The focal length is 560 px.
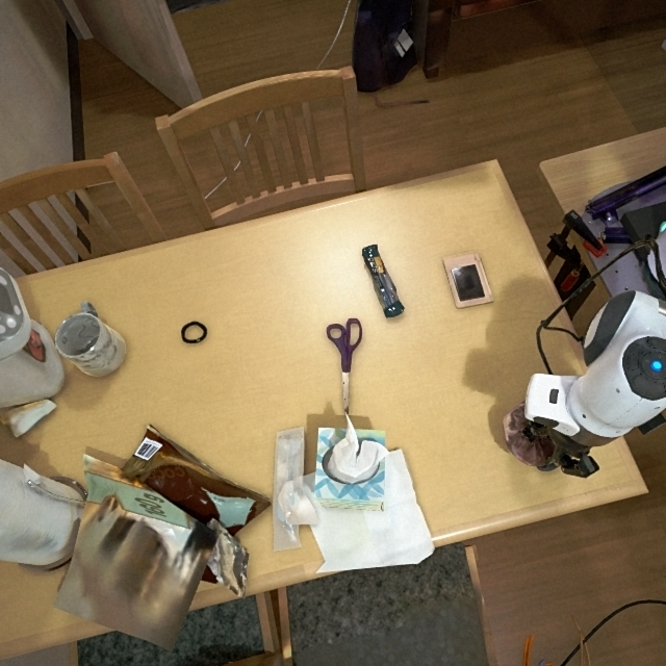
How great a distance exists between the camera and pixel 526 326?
1.096 meters

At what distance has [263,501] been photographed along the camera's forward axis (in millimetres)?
991

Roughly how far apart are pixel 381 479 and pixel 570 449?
0.283 metres

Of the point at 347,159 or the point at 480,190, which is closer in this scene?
the point at 480,190

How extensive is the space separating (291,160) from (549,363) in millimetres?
1563

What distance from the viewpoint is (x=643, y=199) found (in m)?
1.159

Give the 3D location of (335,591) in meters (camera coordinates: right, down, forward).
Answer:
(0.006, 0.564, 1.212)

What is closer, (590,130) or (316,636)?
(316,636)

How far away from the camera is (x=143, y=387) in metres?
1.113

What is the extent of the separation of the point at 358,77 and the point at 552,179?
140.4cm

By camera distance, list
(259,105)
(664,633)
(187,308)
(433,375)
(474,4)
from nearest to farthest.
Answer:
(433,375), (187,308), (259,105), (664,633), (474,4)

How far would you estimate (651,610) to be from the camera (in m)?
1.552

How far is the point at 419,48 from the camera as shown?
230.6 centimetres

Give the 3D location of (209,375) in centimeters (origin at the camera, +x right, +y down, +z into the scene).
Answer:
(-24.7, 8.4, 111.2)

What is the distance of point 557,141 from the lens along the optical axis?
2.218 m

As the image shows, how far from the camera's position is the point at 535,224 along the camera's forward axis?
81.68 inches

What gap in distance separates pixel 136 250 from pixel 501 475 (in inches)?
35.34
